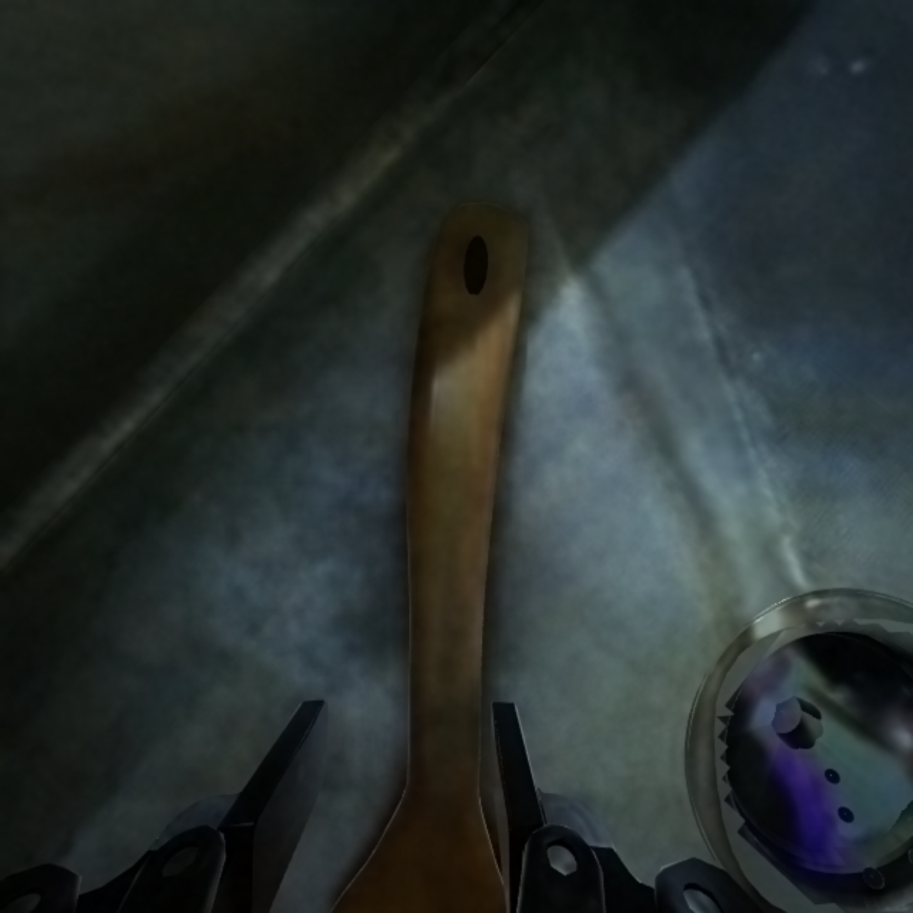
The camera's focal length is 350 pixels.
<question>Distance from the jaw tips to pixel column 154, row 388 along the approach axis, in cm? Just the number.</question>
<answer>1.6</answer>
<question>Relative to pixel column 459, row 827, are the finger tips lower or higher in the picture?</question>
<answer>higher</answer>
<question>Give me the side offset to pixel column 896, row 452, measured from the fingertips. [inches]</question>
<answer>6.8 right</answer>
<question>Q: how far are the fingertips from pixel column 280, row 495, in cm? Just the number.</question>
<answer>8.5</answer>
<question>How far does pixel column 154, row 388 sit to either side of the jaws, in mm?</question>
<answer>95 left</answer>
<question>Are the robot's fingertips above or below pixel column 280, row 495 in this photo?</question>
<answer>below</answer>
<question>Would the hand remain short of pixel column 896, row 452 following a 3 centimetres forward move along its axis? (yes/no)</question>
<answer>no</answer>
